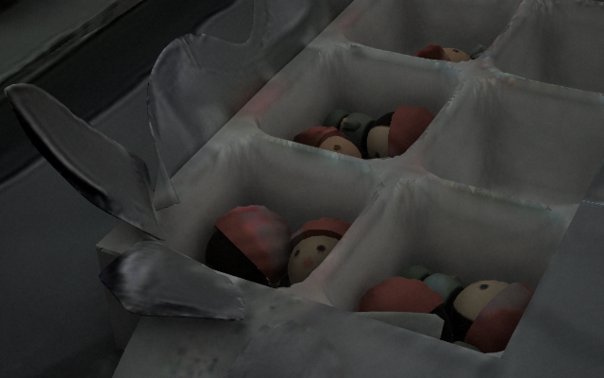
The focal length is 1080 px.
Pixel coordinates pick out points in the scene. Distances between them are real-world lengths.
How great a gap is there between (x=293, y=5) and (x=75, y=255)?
0.084m

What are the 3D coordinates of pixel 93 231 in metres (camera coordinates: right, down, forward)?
(-0.051, 0.010, 0.265)

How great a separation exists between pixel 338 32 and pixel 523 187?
6.2 cm

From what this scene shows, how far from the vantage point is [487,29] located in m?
0.304

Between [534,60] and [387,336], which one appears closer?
[387,336]

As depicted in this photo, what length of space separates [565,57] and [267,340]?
147 mm

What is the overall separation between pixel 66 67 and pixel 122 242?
133 millimetres

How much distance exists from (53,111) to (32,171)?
0.082m

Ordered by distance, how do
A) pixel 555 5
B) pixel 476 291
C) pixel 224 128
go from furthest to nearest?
1. pixel 555 5
2. pixel 224 128
3. pixel 476 291

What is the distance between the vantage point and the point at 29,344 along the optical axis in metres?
0.233

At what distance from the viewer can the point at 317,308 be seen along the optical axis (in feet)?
0.637

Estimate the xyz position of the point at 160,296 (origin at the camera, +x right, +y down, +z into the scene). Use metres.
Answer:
(-0.024, 0.018, 0.185)

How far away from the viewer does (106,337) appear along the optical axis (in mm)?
234

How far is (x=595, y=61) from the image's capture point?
293 mm

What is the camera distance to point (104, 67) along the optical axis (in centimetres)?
33.2

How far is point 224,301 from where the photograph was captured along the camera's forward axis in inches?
7.41

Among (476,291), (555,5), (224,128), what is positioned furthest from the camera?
(555,5)

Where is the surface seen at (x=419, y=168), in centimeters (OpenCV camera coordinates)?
(2.5, -0.4, 23.0)

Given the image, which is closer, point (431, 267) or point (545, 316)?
point (545, 316)

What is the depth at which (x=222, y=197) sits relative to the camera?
0.243m

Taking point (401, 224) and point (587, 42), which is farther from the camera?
point (587, 42)

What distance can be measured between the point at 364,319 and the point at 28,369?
0.258ft

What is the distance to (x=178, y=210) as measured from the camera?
0.753 ft
